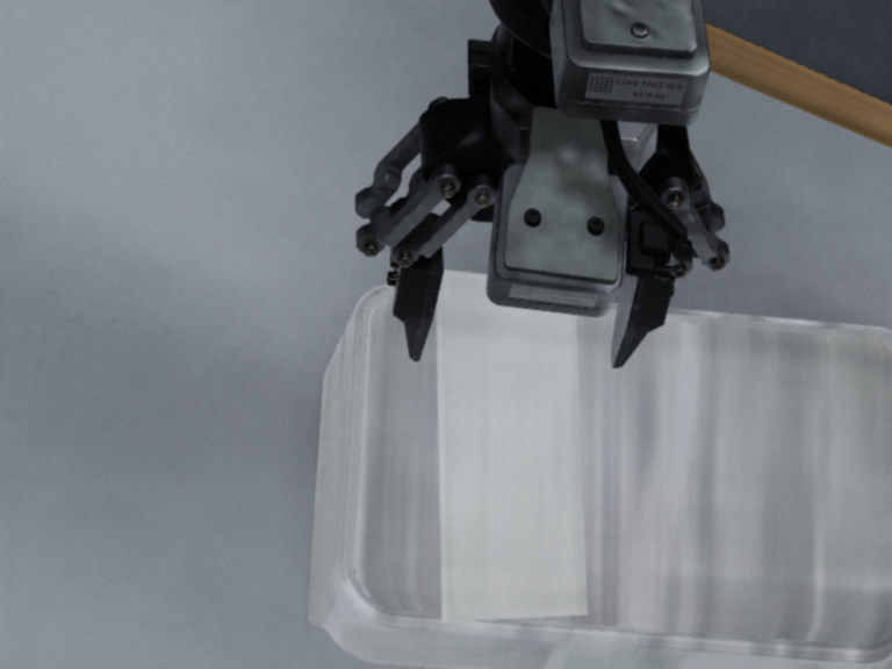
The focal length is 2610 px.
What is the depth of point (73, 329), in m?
1.061
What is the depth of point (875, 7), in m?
1.582
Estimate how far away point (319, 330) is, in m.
1.074
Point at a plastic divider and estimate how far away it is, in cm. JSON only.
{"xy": [486, 408], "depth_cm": 97.0}
